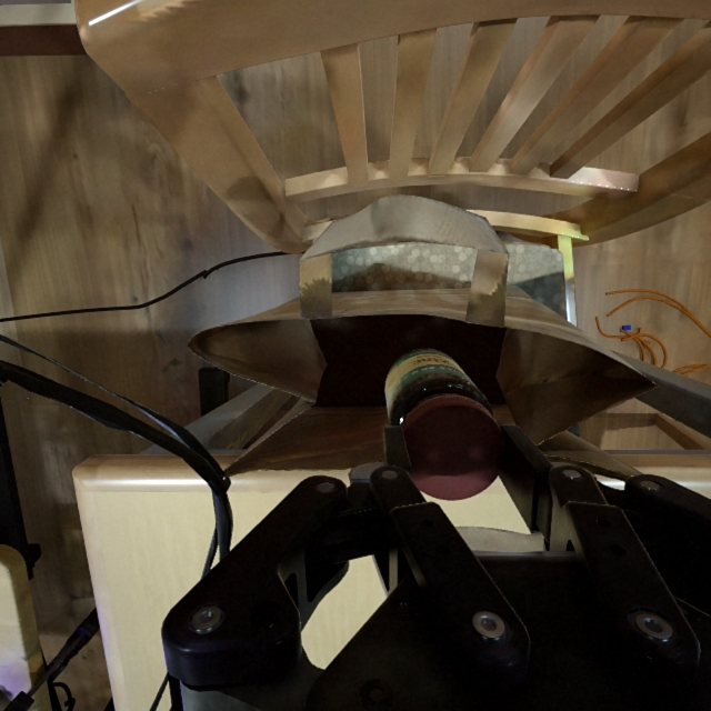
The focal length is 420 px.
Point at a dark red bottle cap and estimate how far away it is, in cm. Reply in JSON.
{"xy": [460, 458], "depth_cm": 15.9}
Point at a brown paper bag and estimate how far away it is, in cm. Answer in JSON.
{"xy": [304, 337], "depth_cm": 48.7}
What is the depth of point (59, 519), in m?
1.254
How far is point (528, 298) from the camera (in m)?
0.512
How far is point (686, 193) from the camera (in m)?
0.409
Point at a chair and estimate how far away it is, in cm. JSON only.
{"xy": [153, 36], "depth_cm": 20.2}
